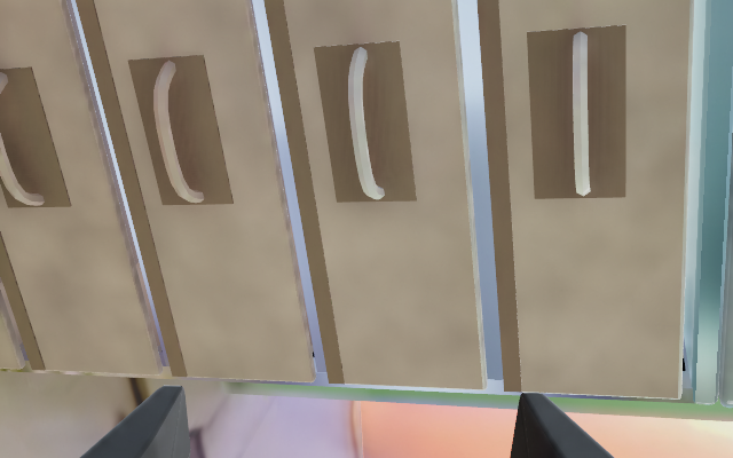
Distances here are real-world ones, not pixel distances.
The distance of the spot at pixel x=158, y=192 from the spot at pixel x=104, y=258 is about 0.031 m.
The depth of the spot at pixel x=616, y=109 is 0.198 m.
A straight line from the spot at pixel x=266, y=50 to the spot at pixel x=600, y=120 would be 0.087 m long.
The straight-line distance between the spot at pixel x=569, y=87 and the spot at pixel x=710, y=387 is 0.094 m.
The spot at pixel x=569, y=87 is at a depth of 0.199 m.
From the viewpoint of this photo, the spot at pixel x=600, y=120 is 0.200 m away.
The spot at pixel x=710, y=387 sits 0.229 m from the camera.
The spot at pixel x=104, y=258 sits 0.256 m from the camera.
